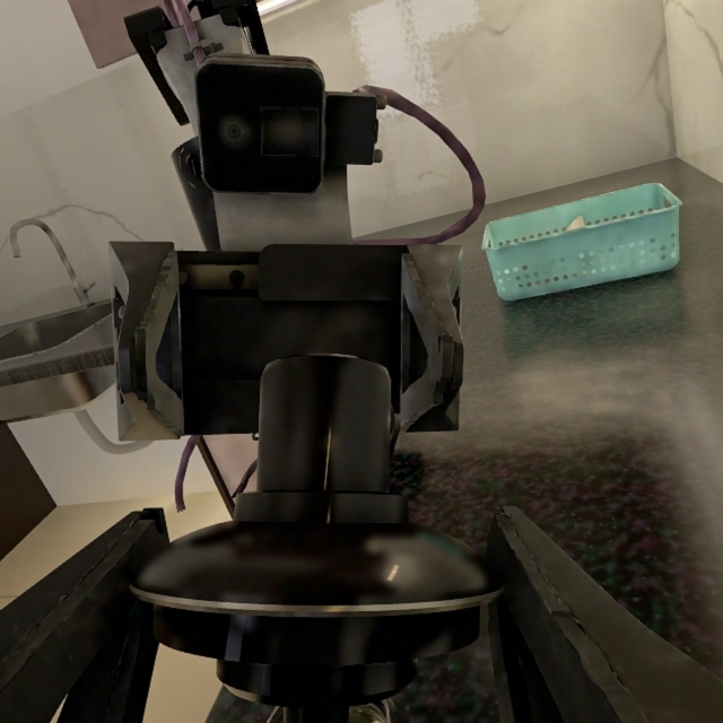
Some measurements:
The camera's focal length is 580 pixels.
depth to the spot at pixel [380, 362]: 22.1 centimetres
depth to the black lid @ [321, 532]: 7.6 centimetres
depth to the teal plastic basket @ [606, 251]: 79.6 centimetres
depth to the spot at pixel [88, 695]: 8.5 centimetres
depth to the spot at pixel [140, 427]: 17.4 centimetres
